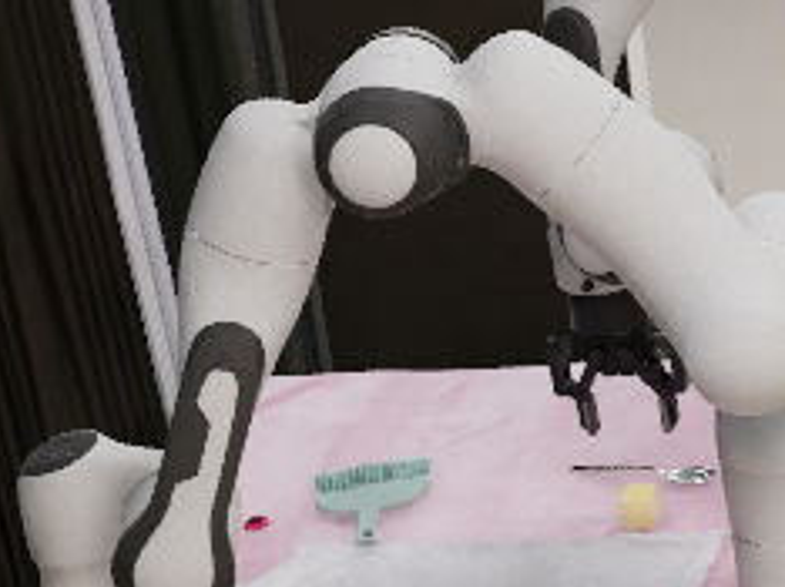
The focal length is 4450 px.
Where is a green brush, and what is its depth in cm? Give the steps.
Location: (363, 501)
Edges: (319, 512), (425, 494)
Size in pixels = √((425 - 319)² + (512 - 494)²) = 108 px
True size ≈ 10.8 cm
Depth = focal length · true size / size in pixels = 4450 · 10.8 / 108 = 445.0 cm
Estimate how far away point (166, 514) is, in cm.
355.8
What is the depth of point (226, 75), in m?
5.152
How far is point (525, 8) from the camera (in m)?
5.424
